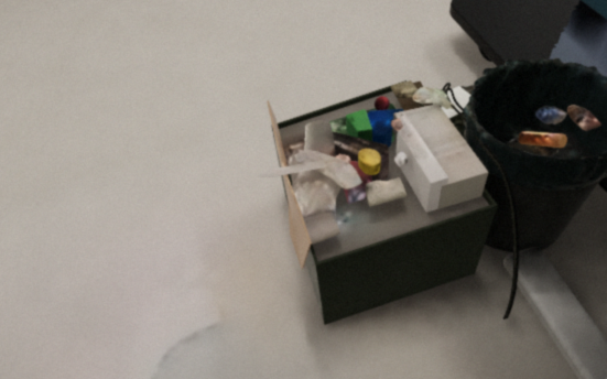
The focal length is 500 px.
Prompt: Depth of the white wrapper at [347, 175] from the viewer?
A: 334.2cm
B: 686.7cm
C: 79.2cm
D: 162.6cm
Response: C

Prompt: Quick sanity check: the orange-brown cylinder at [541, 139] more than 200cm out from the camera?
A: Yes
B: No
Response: B

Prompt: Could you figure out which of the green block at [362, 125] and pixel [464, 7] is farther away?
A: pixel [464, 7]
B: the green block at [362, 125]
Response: A

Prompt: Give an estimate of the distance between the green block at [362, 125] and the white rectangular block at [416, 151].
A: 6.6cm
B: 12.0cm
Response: B

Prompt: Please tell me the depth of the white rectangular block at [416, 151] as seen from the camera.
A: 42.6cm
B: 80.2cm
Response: B

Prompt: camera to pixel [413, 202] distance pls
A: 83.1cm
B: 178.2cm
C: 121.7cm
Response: A

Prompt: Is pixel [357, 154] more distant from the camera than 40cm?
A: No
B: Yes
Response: B

